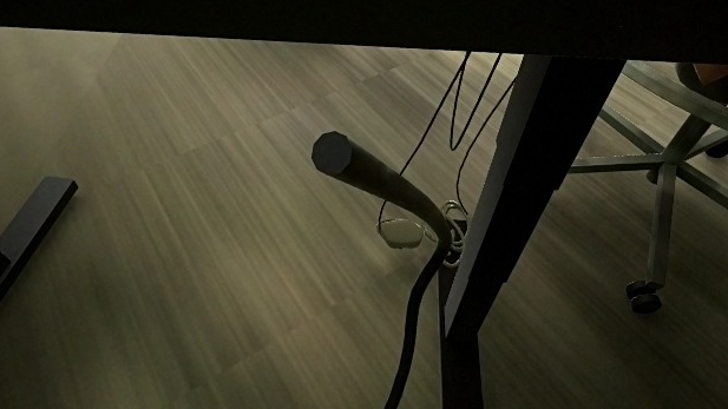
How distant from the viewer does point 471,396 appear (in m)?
0.859

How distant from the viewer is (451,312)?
881 millimetres

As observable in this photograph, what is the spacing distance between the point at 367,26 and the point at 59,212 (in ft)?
3.989

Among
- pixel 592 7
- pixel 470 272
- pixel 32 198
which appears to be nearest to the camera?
pixel 592 7

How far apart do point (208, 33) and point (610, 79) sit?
16.06 inches

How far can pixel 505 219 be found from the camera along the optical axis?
24.16 inches

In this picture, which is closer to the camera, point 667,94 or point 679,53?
point 679,53

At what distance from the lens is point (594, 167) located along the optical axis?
1122 mm

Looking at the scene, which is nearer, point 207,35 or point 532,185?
point 207,35

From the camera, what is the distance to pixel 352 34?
0.140 m

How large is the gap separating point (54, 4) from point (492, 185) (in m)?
0.551

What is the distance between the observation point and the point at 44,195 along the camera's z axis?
1.116 m

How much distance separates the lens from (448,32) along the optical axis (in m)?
0.137

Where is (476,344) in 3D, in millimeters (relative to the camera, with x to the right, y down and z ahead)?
(218, 273, 919)

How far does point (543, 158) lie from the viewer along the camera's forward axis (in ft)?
1.708

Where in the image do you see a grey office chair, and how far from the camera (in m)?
(713, 105), 0.707 m

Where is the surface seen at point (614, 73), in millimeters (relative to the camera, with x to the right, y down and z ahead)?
(228, -119, 432)
